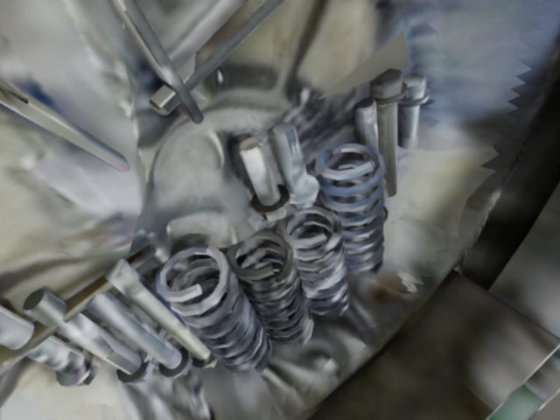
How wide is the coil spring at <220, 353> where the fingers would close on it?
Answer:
Probably around 0.6 inches.
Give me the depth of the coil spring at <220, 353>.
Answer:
3.3 inches or so.
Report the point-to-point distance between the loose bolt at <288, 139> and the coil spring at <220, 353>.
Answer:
2.2 inches
